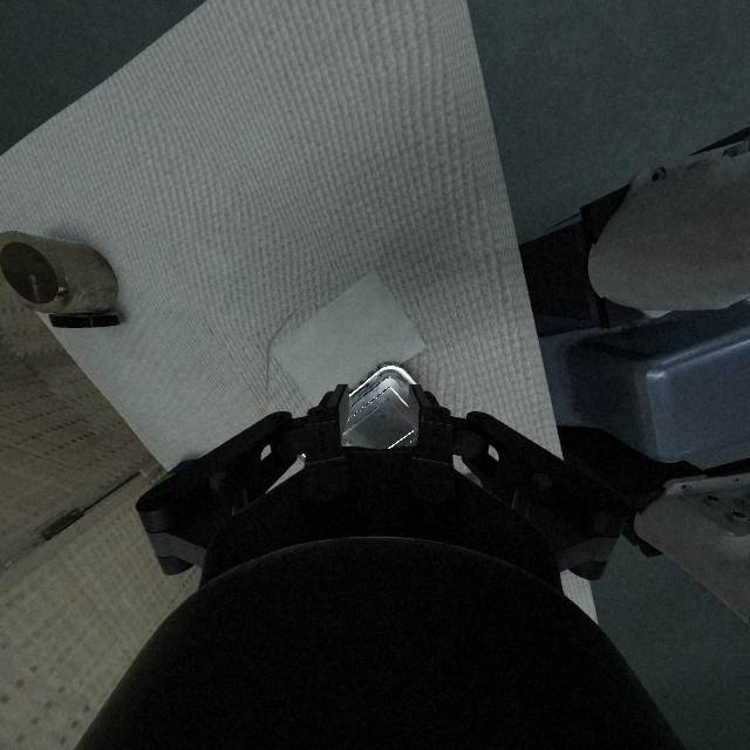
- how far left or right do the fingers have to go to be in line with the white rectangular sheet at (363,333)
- left: 0.9 inches
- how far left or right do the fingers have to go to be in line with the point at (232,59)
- left: 6.9 inches
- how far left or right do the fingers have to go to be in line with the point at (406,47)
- right: 1.2 inches
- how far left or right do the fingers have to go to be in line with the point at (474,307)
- right: 5.6 inches
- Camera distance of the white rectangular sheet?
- 14.6 inches
